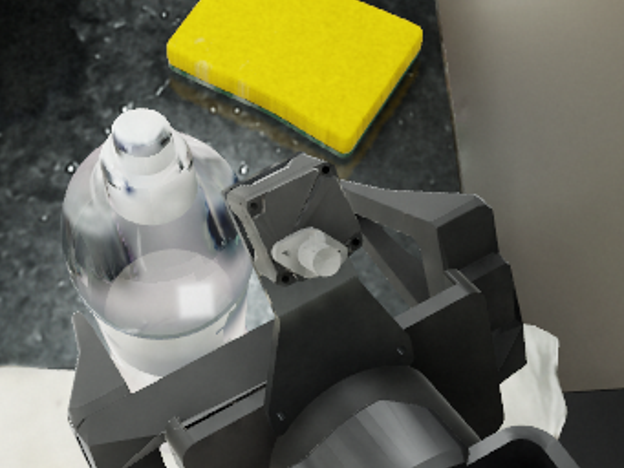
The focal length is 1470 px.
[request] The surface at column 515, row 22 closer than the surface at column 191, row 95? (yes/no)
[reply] No
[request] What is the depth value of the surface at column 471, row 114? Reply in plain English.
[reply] It's about 1.83 metres away.
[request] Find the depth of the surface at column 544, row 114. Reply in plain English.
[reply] About 1.83 metres.
